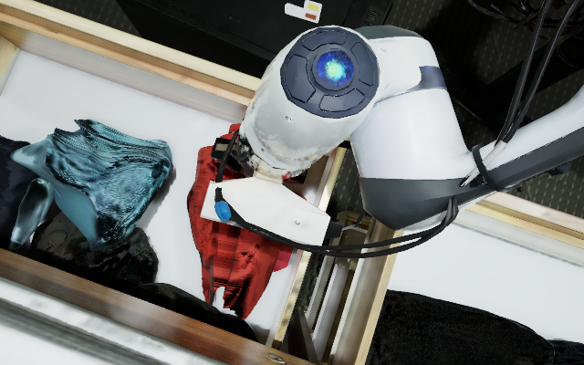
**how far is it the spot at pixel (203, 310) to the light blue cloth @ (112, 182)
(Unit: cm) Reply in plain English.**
Looks like 23cm.

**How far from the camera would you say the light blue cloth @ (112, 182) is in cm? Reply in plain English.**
The light blue cloth @ (112, 182) sits about 61cm away.

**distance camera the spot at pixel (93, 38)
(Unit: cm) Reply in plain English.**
59cm from the camera.

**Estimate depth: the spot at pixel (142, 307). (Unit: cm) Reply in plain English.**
That's 42cm.

